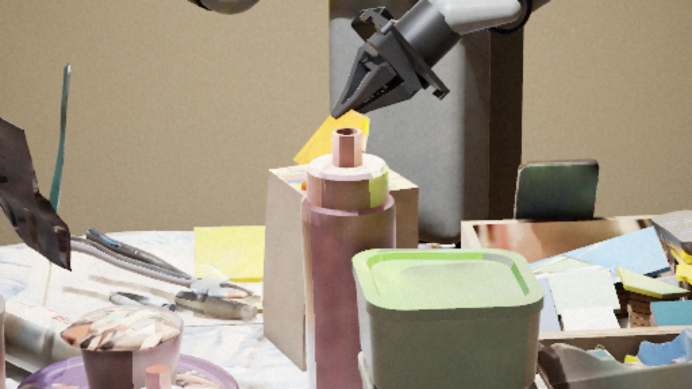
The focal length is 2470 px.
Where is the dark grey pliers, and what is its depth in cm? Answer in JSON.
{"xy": [156, 268], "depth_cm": 235.6}
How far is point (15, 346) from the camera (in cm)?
219.8
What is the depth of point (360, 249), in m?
2.041
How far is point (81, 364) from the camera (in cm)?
206.0
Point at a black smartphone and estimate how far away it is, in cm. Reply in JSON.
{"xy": [565, 187], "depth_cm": 233.5}
